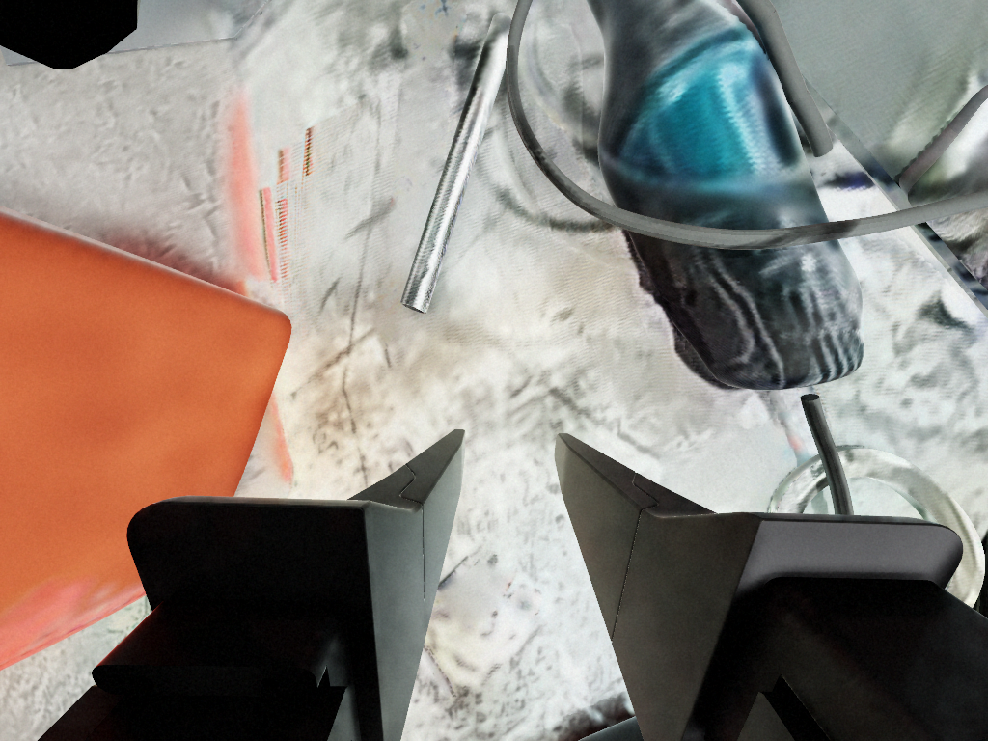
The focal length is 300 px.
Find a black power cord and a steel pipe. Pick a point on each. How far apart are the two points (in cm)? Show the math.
Black power cord: at (837, 478), depth ≈ 18.3 cm
Steel pipe: at (492, 77), depth ≈ 23.4 cm
Gap across the image ≈ 36.7 cm
Depth gap = 23.4 - 18.3 = 5.1 cm
Straight-line distance = √(gap across the image² + depth gap²) = √(36.7² + 5.1²) = 37.1 cm
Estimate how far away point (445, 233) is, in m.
0.229
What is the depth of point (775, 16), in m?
0.160
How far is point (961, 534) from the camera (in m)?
0.185
